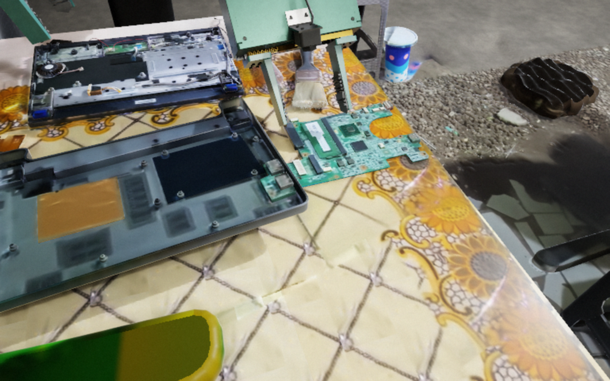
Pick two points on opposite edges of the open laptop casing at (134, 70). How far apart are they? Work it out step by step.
Real size ≈ 27.2 cm
Edge pixels: (30, 87), (231, 56)
Size in pixels = √((231 − 30)² + (87 − 56)²) = 203 px
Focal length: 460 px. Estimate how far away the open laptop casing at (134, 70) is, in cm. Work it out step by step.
Depth = focal length × real size ÷ size in pixels = 460 × 27.2 ÷ 203 = 61.6 cm
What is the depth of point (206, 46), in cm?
69.9
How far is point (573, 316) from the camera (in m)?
1.402
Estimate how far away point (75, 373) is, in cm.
34.0
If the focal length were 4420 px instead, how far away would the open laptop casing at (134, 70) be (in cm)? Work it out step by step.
Depth = focal length × real size ÷ size in pixels = 4420 × 27.2 ÷ 203 = 592.2 cm
